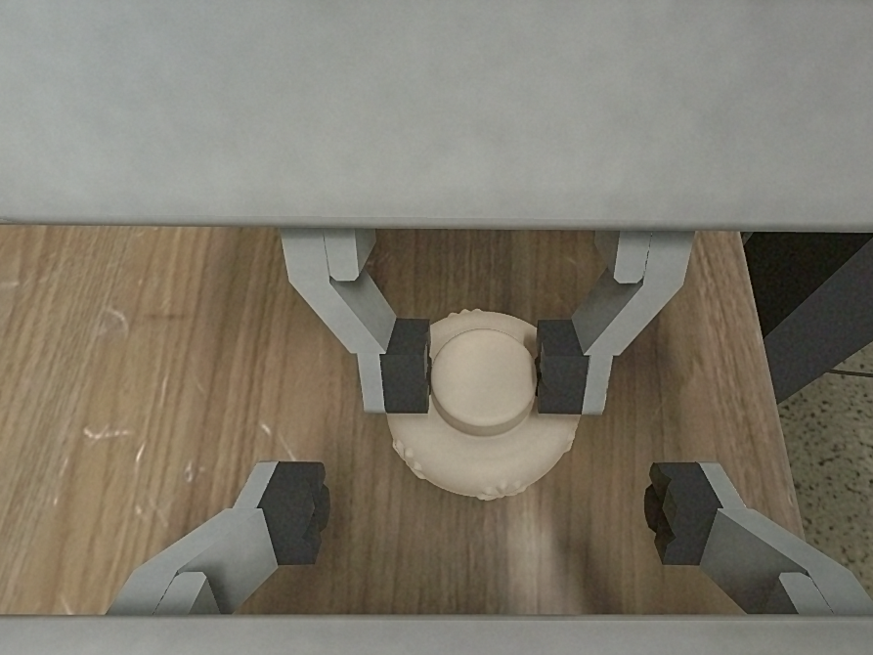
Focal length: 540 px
> Which side of the fingers is the surface at (9, 343) on, and how far over? Give it in inches.
8.6 inches to the left
> Which side of the fingers is the surface at (59, 423) on, and how far over? Give it in inches.
7.3 inches to the left
> Which side of the fingers is the surface at (665, 587) on, and how far over? Give it in inches.
2.8 inches to the right
